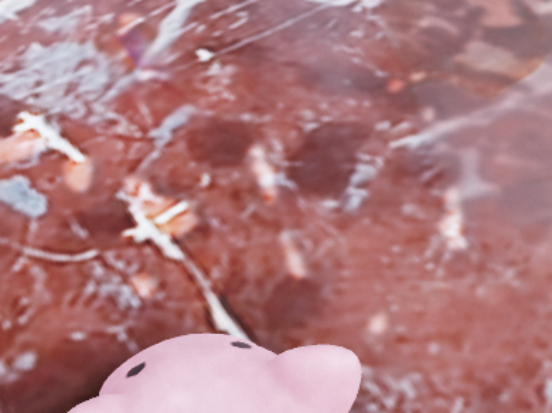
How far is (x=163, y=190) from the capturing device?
6.43 inches

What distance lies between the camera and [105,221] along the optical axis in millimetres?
160

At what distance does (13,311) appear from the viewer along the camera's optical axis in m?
0.151

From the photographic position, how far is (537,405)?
5.71 inches

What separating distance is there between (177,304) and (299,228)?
0.067 feet

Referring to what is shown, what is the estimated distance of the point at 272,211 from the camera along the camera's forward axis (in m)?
0.162

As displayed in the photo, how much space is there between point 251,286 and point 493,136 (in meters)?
0.044

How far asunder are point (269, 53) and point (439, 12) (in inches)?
1.13

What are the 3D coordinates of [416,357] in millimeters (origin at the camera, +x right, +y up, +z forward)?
(18, -19, 149)

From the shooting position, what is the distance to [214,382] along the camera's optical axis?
0.118 m

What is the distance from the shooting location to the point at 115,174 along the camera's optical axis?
0.540 ft

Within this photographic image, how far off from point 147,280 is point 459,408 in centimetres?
4.4

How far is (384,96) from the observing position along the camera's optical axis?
0.573 ft

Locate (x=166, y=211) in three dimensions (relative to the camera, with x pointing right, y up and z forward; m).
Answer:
(-0.015, -0.001, 0.161)

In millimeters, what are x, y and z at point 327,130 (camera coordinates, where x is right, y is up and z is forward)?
(8, 11, 170)

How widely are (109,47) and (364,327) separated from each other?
62mm

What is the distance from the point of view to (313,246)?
15.8cm

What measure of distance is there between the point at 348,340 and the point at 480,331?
0.017 m
